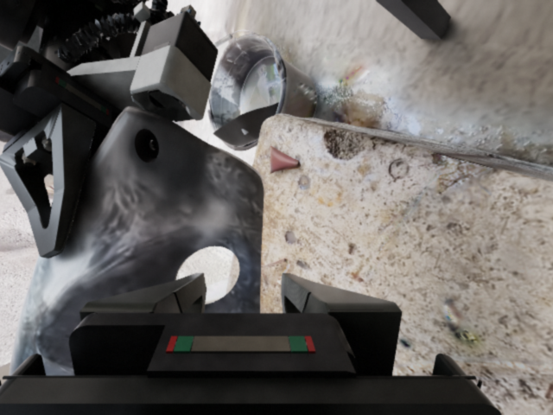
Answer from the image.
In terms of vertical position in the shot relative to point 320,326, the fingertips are further up.
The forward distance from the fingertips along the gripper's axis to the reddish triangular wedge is 32.6 centimeters.
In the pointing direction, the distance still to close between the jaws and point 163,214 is 1.7 centimeters.
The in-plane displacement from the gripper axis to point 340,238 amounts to 13.3 centimeters to the right and 6.7 centimeters down.
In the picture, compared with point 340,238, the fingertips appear lower.
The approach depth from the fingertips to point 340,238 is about 24.3 centimeters.
